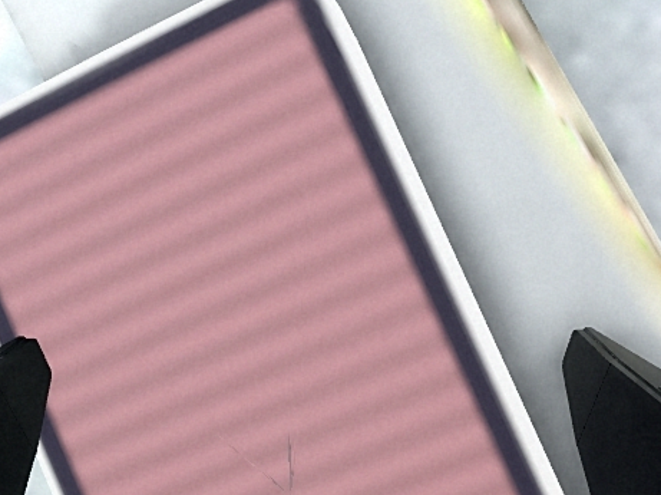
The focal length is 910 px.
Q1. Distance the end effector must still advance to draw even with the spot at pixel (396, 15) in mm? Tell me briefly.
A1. Around 47 mm forward.

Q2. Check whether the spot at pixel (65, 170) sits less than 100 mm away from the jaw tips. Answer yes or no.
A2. yes

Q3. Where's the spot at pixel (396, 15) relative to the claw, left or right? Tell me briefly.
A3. Looks like right.

